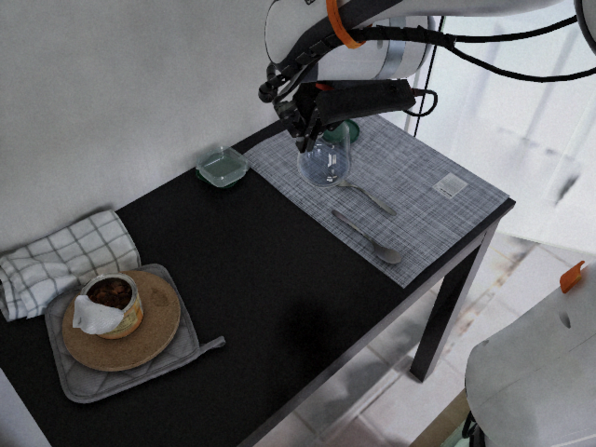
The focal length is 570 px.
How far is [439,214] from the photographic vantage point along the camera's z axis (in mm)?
1104

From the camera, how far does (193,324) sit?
36.71 inches

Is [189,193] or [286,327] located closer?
[286,327]

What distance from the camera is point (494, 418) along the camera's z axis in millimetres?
440

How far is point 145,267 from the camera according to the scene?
38.96 inches

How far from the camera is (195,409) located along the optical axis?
839 mm

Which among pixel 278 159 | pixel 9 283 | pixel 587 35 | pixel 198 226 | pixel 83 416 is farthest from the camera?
pixel 278 159

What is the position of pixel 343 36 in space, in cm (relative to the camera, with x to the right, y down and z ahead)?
(3.9, -16.3, 50.1)

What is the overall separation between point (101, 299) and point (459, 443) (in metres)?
0.560

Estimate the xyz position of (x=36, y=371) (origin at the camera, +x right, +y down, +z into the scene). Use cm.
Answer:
(-39.7, 22.4, 87.2)

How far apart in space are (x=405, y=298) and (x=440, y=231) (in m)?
0.171

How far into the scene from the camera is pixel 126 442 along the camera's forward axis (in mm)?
804

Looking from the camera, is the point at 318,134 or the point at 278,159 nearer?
the point at 318,134

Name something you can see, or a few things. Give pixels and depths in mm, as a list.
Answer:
- spoon [384,253]: 1034 mm
- small food container [220,161]: 1180 mm
- grey pot holder [170,358]: 881 mm
- open can [117,328]: 865 mm

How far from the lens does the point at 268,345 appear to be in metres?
0.910

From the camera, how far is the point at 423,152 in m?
1.222

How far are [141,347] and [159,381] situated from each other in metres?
0.059

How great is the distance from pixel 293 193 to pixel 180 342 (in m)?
0.382
